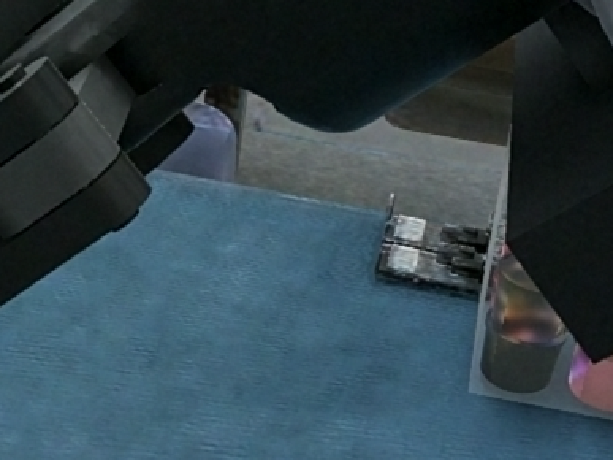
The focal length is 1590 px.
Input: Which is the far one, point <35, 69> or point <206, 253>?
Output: Point <206, 253>
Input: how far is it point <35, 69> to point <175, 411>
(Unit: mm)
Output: 455 mm
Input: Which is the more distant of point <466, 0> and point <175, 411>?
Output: Point <175, 411>
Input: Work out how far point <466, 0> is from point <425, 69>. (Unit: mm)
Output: 17 mm
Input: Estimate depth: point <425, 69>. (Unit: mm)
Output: 253 mm
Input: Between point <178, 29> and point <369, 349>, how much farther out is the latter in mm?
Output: 483 mm
